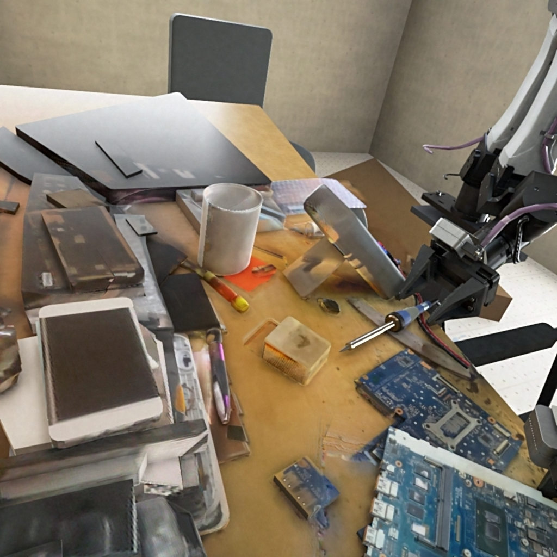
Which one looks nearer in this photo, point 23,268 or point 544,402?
point 23,268

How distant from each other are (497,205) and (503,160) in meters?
0.063

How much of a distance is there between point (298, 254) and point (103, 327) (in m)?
0.369

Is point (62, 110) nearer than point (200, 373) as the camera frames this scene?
No

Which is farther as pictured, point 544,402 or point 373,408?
point 544,402

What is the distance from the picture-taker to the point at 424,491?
365 mm

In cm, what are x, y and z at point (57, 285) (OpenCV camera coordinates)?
(-23.5, 0.8, 45.6)

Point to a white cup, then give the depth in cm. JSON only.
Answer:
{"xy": [226, 243], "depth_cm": 54.9}

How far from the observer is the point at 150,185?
0.714 m

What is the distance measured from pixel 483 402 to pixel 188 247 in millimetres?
434

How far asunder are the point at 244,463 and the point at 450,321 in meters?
1.758

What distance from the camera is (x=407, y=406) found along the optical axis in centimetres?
44.3

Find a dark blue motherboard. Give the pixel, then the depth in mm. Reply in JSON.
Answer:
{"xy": [416, 386], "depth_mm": 468}

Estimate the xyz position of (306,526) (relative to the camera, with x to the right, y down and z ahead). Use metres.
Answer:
(0.022, 0.194, 0.335)

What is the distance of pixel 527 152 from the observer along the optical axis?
1.856 feet

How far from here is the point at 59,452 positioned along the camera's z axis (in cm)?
28.2

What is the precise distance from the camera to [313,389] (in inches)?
17.76

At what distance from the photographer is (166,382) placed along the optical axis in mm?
373

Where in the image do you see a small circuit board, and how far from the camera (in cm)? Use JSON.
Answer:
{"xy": [309, 491], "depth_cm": 35.0}

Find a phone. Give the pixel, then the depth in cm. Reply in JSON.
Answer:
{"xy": [103, 385], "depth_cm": 30.7}

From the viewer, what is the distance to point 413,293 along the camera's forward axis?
60.3 cm
